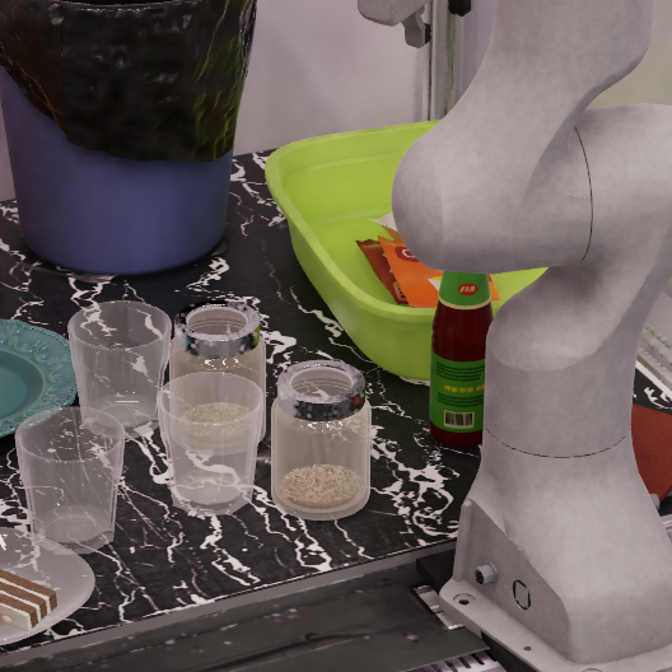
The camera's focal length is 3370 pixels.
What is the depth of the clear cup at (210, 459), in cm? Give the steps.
True size ≈ 11.5 cm
Endpoints: (210, 371), (210, 515)
Size in pixels = 515 − 371 = 144 px
Distance = focal length × true size / size in pixels = 3370 × 11.5 / 144 = 269.1 cm
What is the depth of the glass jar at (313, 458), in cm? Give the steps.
True size ≈ 7.8 cm
Endpoints: (271, 458), (370, 459)
Size in pixels = √((370 − 271)² + (459 − 458)²) = 99 px
Distance = focal length × true size / size in pixels = 3370 × 7.8 / 99 = 265.5 cm
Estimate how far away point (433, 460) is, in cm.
274.5
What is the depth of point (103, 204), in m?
2.968
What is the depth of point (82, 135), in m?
2.917
